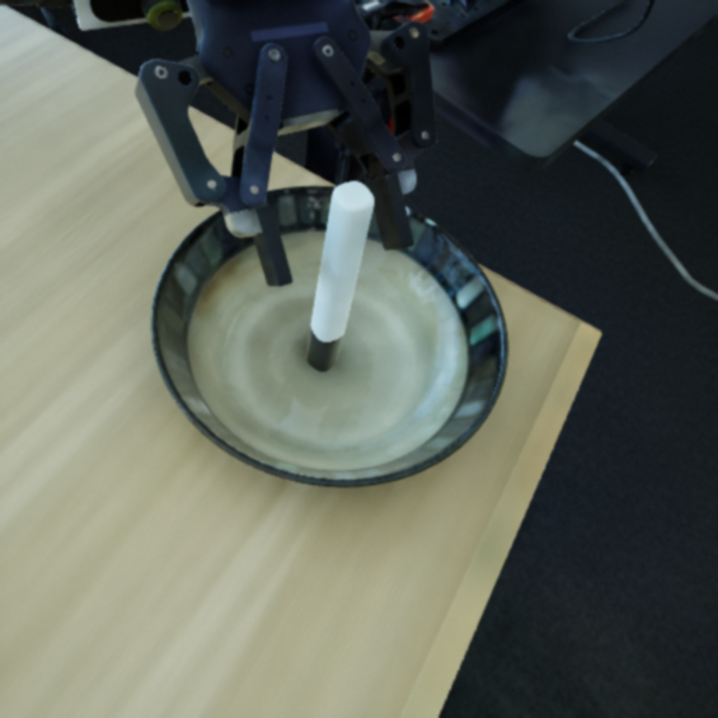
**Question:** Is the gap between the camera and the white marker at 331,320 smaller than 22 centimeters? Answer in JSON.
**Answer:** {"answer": false}

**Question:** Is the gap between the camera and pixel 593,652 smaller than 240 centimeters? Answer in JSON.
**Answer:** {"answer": true}

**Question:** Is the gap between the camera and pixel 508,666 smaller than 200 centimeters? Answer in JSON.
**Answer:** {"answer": true}

